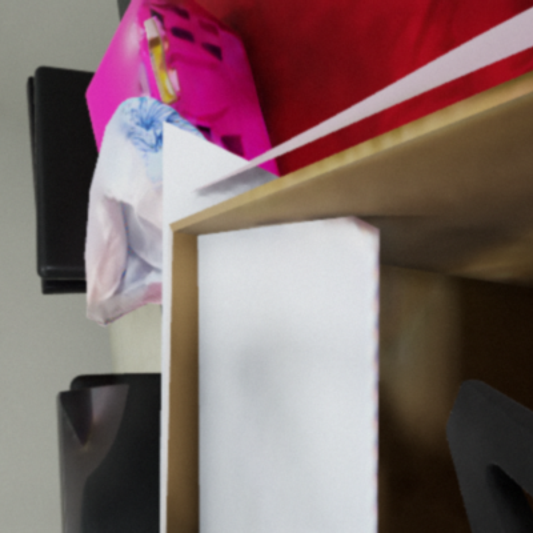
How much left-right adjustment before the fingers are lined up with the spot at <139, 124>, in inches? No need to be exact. Left by 2 in.
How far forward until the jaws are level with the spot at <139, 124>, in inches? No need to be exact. 13 in.
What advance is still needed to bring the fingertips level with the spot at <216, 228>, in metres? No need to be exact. 0.05 m.
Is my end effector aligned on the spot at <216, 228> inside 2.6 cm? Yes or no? Yes.
